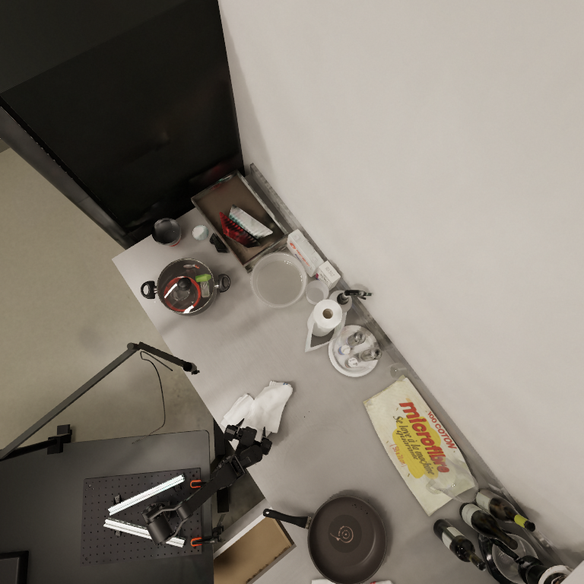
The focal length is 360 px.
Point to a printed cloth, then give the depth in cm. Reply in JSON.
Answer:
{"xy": [396, 404], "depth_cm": 157.0}

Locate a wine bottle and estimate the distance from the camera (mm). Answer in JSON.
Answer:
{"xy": [452, 541], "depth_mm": 1315}

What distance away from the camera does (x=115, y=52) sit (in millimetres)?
993

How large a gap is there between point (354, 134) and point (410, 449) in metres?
1.290

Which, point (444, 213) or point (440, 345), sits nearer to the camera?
point (444, 213)

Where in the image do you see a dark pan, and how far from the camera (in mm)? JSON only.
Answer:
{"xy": [338, 544], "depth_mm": 1440}

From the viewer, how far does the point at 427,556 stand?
1.446 metres

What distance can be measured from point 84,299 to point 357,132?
94.72 inches

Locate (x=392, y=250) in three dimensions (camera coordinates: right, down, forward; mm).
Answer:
(295, -121, 1050)

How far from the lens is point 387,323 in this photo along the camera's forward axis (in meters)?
1.455

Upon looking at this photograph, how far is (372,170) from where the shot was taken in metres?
0.894

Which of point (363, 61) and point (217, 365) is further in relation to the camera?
point (217, 365)

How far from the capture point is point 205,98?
1329 millimetres

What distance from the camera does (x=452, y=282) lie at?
88.7cm

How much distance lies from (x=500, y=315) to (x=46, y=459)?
1.711 meters

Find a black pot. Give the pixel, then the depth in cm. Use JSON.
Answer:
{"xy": [220, 285], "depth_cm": 156.5}

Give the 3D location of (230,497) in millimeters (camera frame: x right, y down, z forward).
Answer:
(-398, 1320, 2303)

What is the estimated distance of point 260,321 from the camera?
5.387 ft

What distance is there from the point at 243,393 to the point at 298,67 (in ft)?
4.030

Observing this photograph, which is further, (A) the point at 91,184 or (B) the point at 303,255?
(B) the point at 303,255

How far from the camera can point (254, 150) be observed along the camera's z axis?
1.595m
